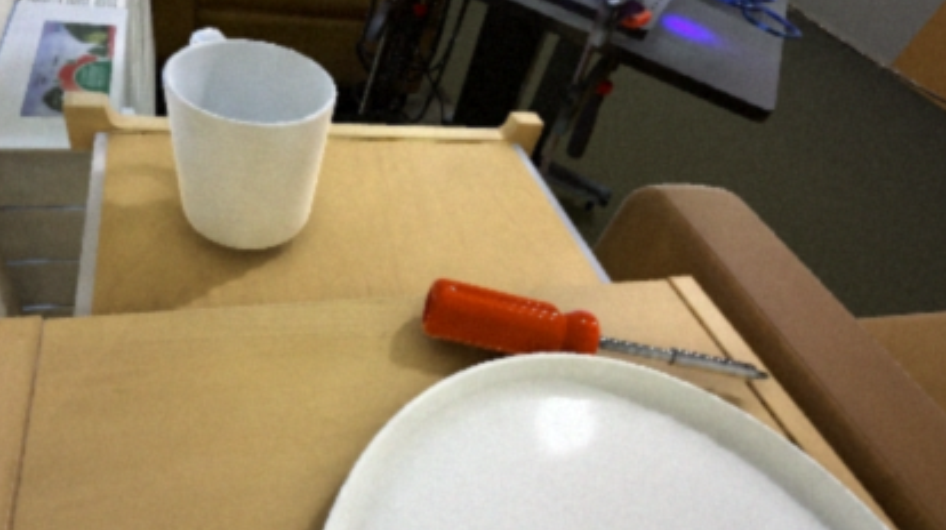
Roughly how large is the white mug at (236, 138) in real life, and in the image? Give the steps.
Actual size: about 12.4 cm
Opposite edges: (213, 241), (259, 41)
Size in the image = sqrt((259 - 213)^2 + (241 - 41)^2) = 205 px
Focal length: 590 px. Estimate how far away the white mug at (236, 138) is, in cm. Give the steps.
Distance from the camera = focal length * actual size / size in the image = 590 * 12.4 / 205 = 35.7 cm
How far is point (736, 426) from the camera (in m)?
0.288
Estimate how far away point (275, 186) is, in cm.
33.0
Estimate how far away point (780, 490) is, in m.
0.277
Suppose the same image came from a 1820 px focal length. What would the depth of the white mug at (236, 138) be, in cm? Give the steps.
Distance from the camera = focal length * actual size / size in the image = 1820 * 12.4 / 205 = 110.1 cm
